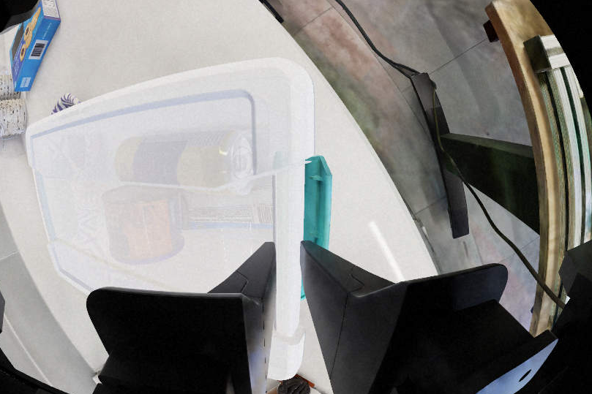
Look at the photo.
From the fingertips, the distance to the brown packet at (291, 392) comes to 29.7 cm.
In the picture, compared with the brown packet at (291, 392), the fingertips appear higher.
